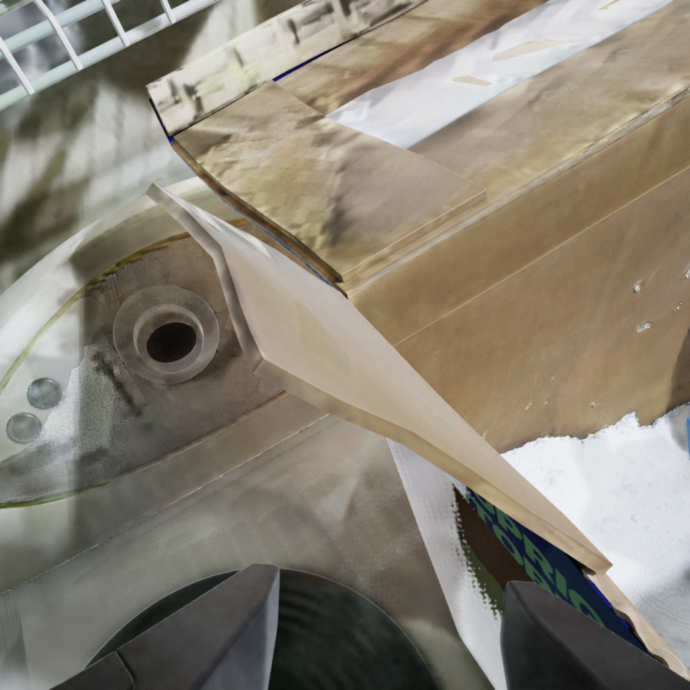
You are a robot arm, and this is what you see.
**The spot at pixel (501, 509) vs the spot at pixel (189, 646): is the first one farther from the camera? Reply YES or NO.**
YES.

**The spot at pixel (445, 226) vs the spot at pixel (665, 451): is the first one farther from the camera? Reply YES or NO.**
NO.

**The spot at pixel (375, 631) vs the spot at pixel (688, 575): is the first one farther from the camera? Reply YES or NO.**
YES.

**quick q: the spot at pixel (572, 656) under 4 centimeters from the cam? Reply YES or NO.**
NO.

**how far between the spot at pixel (688, 575) and the spot at pixel (189, 646)
In cm, please. Number only.**
31.6

**How far does the spot at pixel (501, 509) sit from the spot at pixel (375, 631)? In cm, please. Number only.**
31.3

